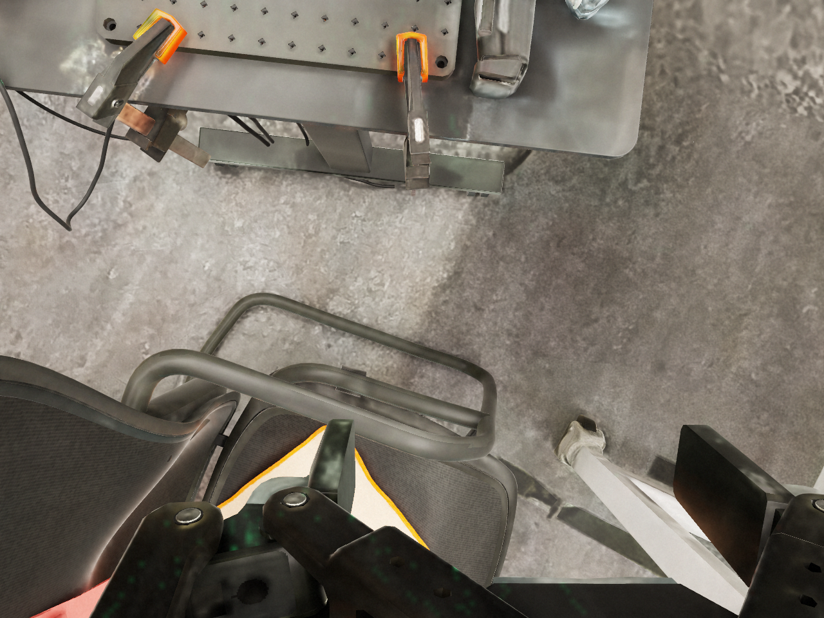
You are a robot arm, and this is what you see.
Measured from the fingertips, point <603, 60> is 45 centimeters away.
For the tool tip to get to point <610, 100>, move it 15 centimeters to the right, 14 centimeters up and 38 centimeters forward.
To line the gripper up with point <317, 65>, it should move 11 centimeters to the left and 17 centimeters up.
The remaining forward travel before the fingers are even with point <317, 65> is 38 centimeters.
